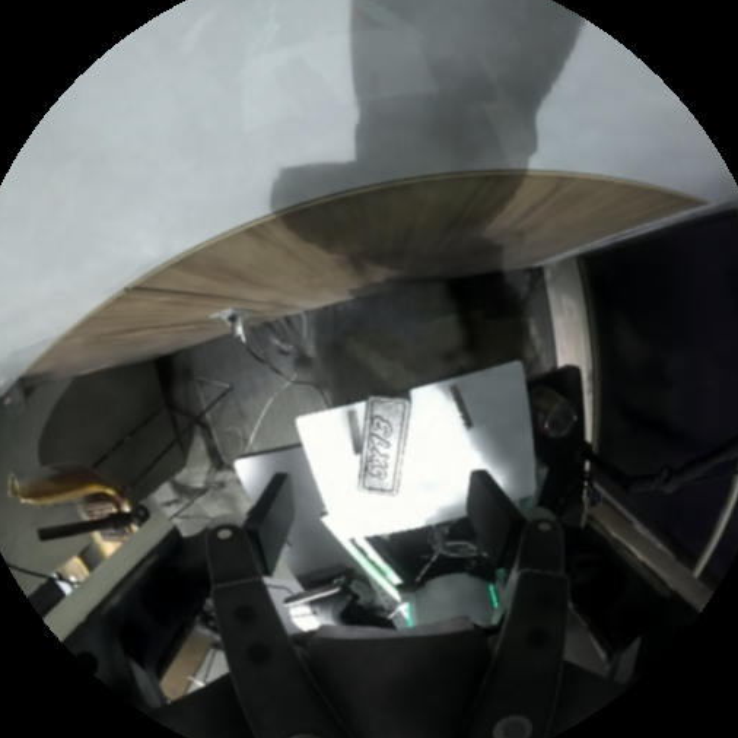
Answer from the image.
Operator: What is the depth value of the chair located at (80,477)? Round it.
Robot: About 16 inches.
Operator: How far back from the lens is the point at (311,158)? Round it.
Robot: About 6 inches.
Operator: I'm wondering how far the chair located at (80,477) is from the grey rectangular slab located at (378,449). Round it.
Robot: About 30 inches.
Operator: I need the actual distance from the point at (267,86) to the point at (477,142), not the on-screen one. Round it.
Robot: About 6 inches.
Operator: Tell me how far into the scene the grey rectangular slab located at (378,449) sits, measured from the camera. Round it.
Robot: About 13 inches.
